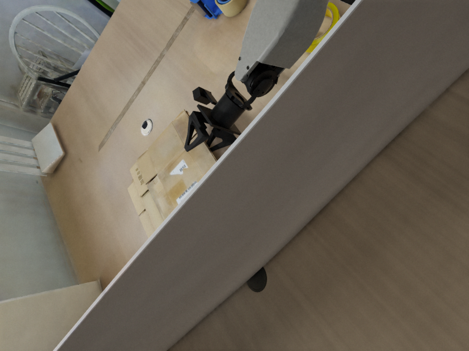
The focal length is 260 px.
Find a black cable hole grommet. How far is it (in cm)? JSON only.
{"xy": [259, 279], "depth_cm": 61.1}
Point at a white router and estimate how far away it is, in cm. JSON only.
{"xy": [47, 158], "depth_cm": 115.5}
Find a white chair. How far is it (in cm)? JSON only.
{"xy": [15, 20], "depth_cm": 123.2}
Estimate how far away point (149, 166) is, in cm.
71.8
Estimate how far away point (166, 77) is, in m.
0.890
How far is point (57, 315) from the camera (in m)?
0.752
